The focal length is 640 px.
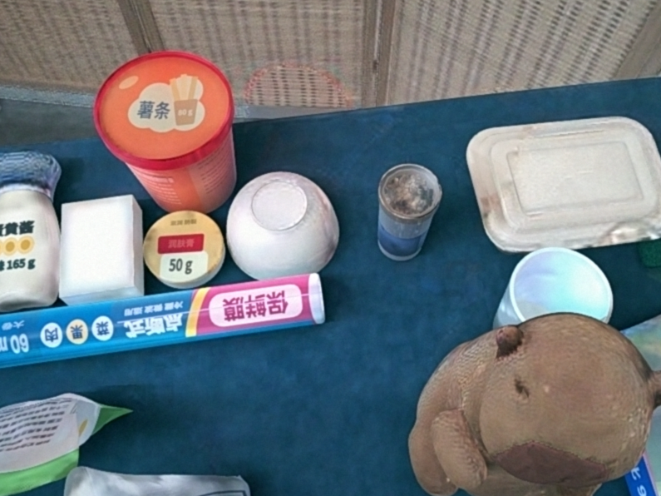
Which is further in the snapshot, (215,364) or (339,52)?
(339,52)

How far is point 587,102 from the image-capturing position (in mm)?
687

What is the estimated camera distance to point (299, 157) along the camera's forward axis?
2.166 ft

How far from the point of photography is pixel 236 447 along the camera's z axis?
21.23 inches

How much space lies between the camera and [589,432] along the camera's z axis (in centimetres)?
35.3

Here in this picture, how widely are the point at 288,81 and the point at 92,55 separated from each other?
16.82 inches

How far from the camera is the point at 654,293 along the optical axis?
59.2 cm

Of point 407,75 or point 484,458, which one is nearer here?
point 484,458

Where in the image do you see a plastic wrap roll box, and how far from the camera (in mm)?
[15, 331], 537 mm

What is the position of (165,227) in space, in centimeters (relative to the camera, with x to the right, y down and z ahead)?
(-15.4, -1.9, 60.2)

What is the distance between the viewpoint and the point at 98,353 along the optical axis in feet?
1.809

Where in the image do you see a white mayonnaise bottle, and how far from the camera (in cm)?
[33, 236], 57.5 cm

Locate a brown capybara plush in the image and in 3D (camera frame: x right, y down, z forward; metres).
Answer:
[513, 416], at (0.107, 0.099, 0.370)

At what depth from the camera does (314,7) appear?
1257mm

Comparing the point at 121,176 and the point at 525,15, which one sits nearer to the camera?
the point at 121,176

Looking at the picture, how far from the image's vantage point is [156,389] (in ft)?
1.839

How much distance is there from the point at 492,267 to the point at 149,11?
3.230 ft

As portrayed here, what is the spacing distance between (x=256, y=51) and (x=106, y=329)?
96.3 cm

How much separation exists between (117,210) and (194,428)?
21.0 cm

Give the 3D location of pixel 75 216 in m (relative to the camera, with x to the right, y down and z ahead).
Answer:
(-0.233, -0.028, 0.595)
